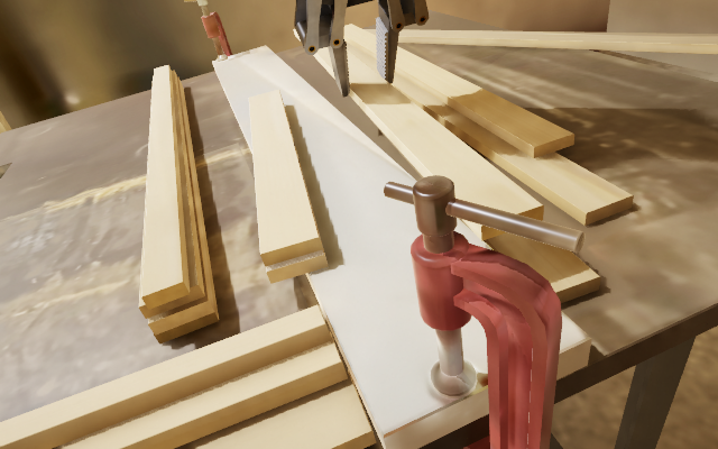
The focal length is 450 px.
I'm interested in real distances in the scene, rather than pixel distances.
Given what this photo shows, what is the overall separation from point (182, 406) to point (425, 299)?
12.5cm

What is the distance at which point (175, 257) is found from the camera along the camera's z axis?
25.8 centimetres

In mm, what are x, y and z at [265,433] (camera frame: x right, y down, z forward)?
(-39, 87, 189)

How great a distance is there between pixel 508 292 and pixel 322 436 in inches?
4.09

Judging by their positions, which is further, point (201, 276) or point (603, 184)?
point (603, 184)

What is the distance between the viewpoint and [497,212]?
4.73 inches

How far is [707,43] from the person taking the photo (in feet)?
1.439

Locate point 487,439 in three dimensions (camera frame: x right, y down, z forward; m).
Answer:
(0.056, 0.094, 0.198)

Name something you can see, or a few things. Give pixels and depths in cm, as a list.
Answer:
- long tan wood strip [141, 387]: 20.8 cm
- red clamp [513, 323]: 14.0 cm

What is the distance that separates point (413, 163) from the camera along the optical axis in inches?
11.33

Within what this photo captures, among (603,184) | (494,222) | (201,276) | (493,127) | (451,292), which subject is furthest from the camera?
(493,127)

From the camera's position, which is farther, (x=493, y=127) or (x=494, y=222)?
(x=493, y=127)

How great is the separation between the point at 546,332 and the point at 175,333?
0.674 feet

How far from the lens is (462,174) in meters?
0.253

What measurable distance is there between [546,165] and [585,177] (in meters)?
0.028

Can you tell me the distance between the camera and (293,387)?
195mm

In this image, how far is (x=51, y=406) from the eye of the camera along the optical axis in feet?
0.723

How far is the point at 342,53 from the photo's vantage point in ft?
1.211
